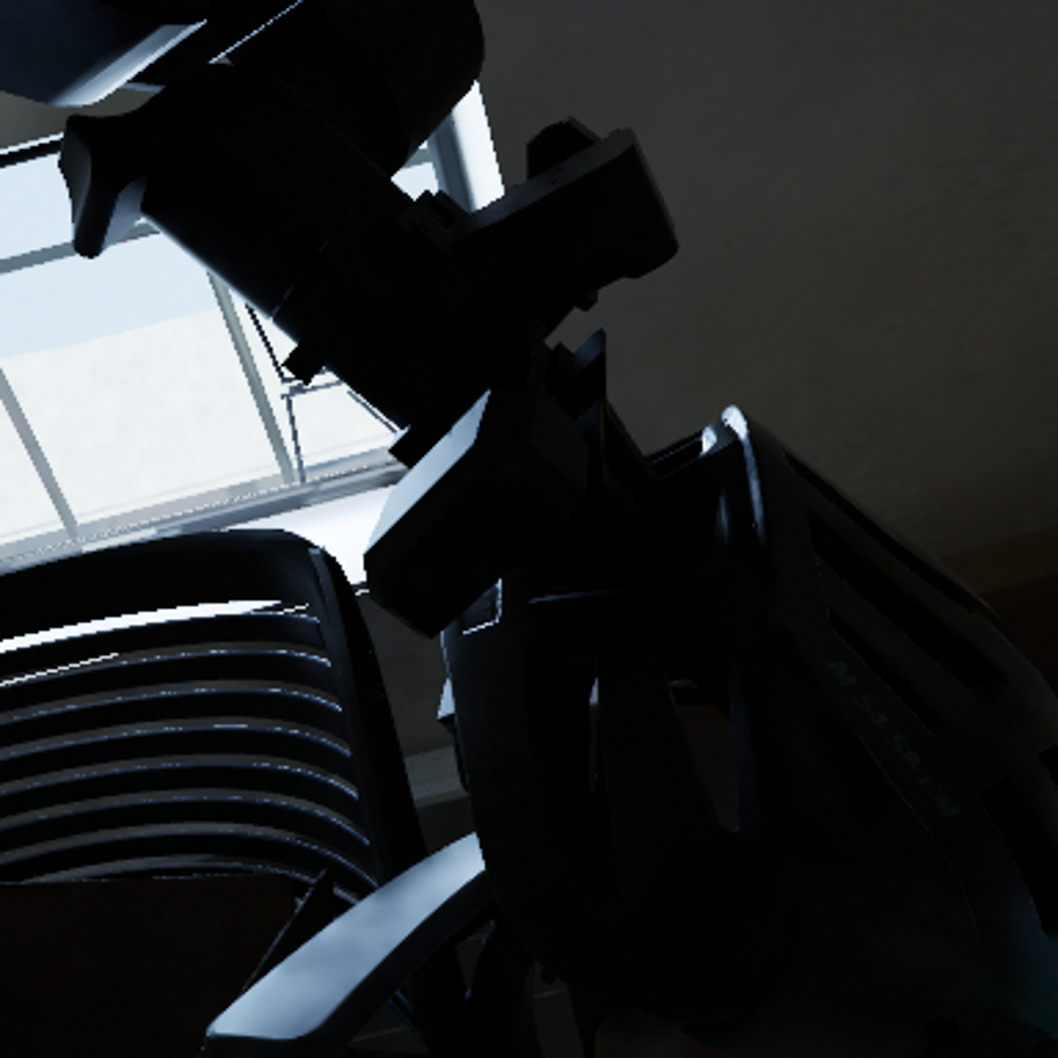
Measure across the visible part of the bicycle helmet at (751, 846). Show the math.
Actual size: about 18.2 cm
Opposite edges: (584, 989), (1007, 628)
Apparent size = sqrt((1007 - 584)^2 + (989 - 628)^2) = 556 px
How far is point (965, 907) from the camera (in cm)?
25.2
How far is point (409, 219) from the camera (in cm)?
25.9
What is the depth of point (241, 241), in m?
0.25
